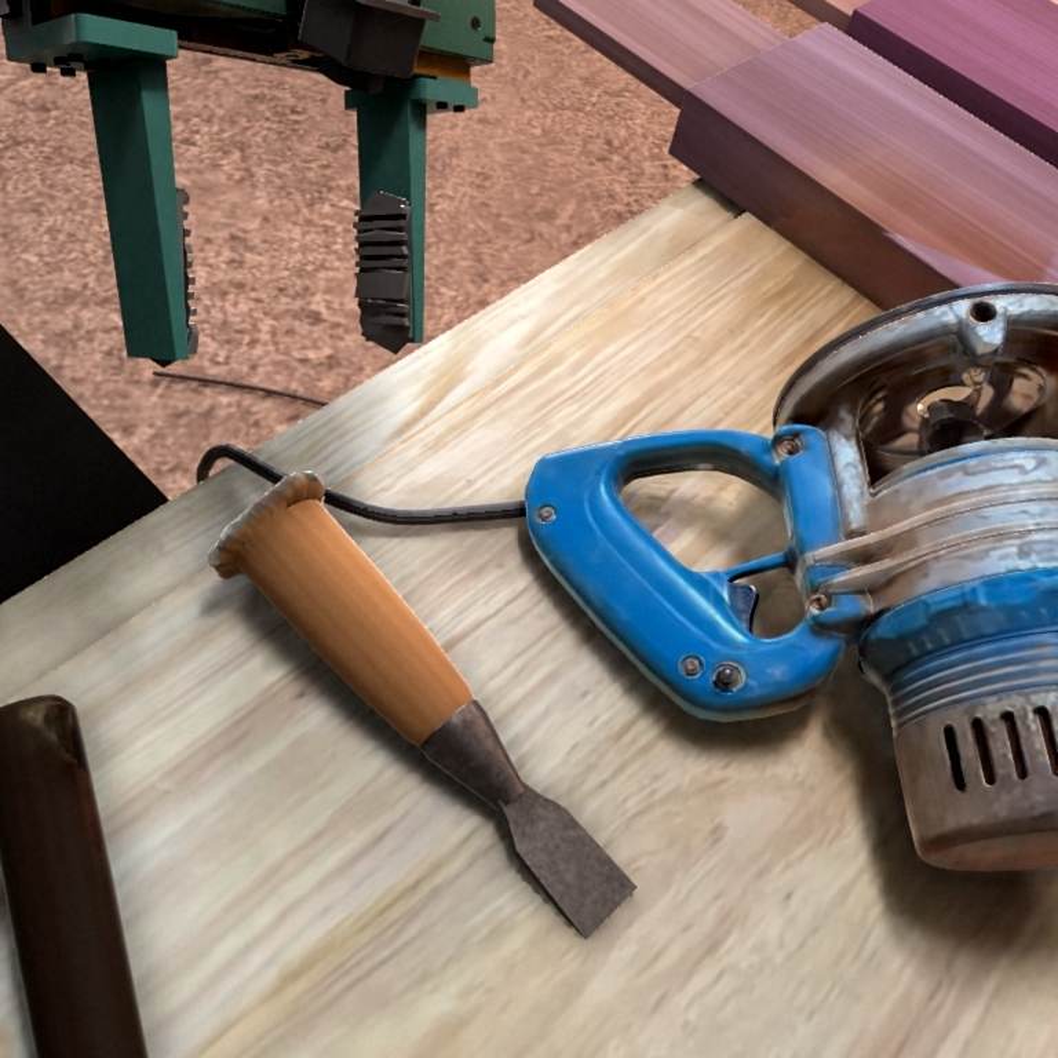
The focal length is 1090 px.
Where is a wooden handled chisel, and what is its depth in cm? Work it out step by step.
Position in the image: (299, 533)
Edge pixels: (249, 507), (633, 891)
Size in the image = √((633 − 249)² + (891 − 507)²) = 543 px
Real size ≈ 19.7 cm
Distance from the camera = focal length × real size ÷ size in the image = 1090 × 19.7 ÷ 543 = 39.5 cm
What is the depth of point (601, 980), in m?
0.371
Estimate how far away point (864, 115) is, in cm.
62.2
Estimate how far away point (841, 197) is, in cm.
57.4
